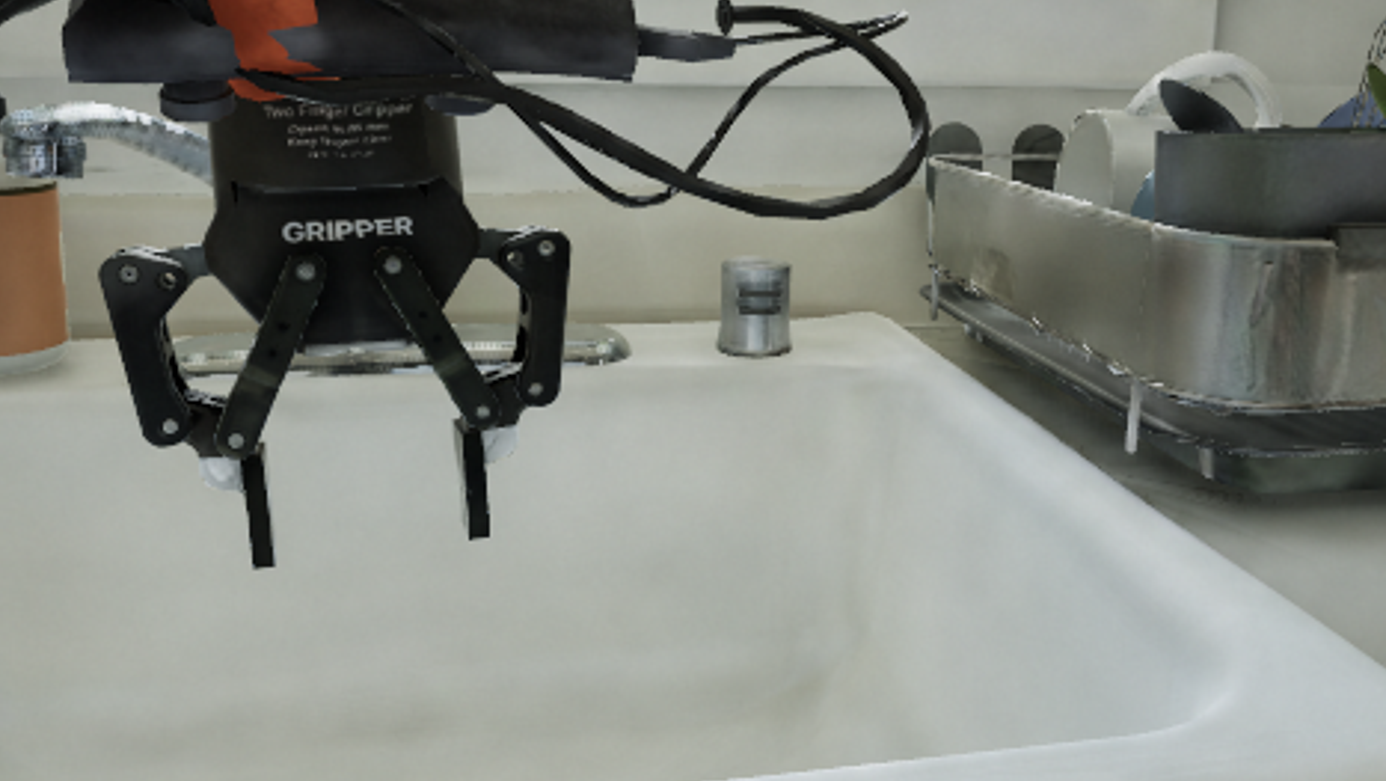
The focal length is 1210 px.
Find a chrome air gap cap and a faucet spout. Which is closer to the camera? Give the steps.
Chrome air gap cap: at (752, 337), depth: about 70.2 cm
Faucet spout: at (57, 144), depth: about 42.2 cm
Compare the depths: 42.2 < 70.2
Answer: faucet spout
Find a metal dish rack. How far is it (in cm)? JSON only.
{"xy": [1061, 304], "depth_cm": 55.6}
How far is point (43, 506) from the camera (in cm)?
61.5
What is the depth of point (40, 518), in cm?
61.6
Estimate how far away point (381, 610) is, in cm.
66.3
